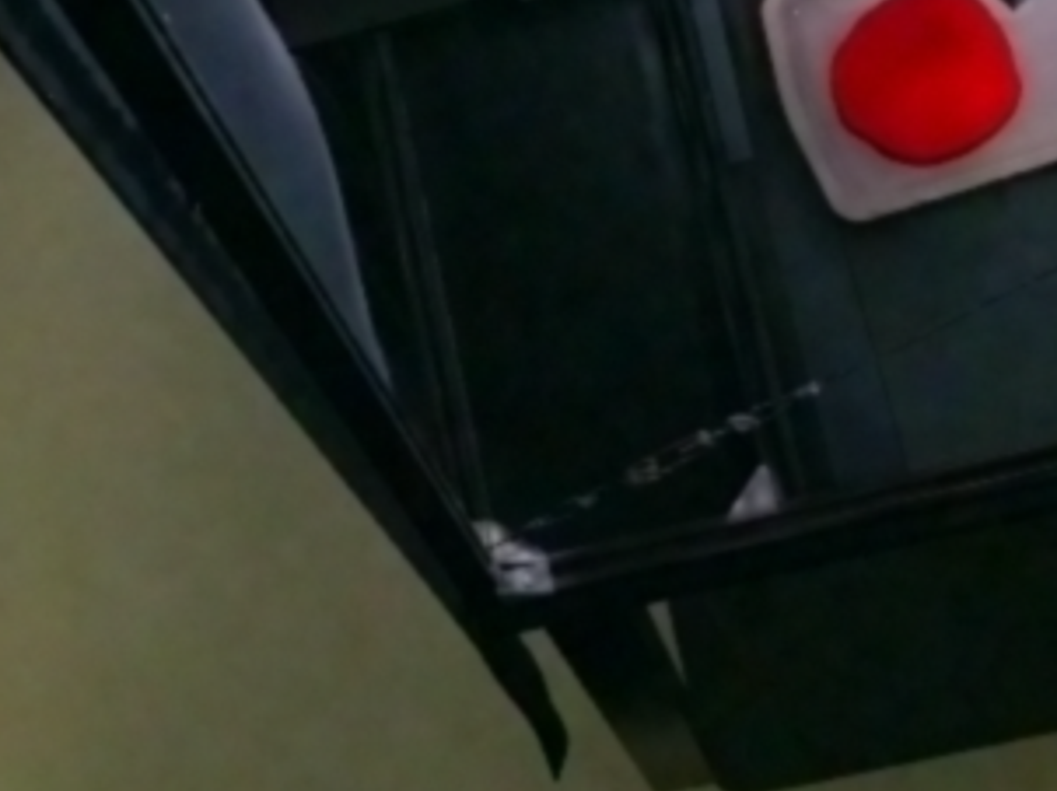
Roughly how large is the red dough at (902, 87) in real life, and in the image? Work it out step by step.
Physical span ≈ 10.1 cm
Edge pixels: (840, 118), (1007, 35)
Span in pixels = √((1007 − 840)² + (118 − 35)²) = 186 px
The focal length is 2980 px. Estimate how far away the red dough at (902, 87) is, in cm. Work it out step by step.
Depth = focal length × physical span ÷ span in pixels = 2980 × 10.1 ÷ 186 = 161.8 cm
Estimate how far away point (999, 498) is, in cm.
157.1
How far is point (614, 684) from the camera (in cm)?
188.5
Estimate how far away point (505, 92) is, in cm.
170.9
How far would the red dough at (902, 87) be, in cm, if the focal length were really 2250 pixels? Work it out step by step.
Depth = focal length × physical span ÷ span in pixels = 2250 × 10.1 ÷ 186 = 122.2 cm
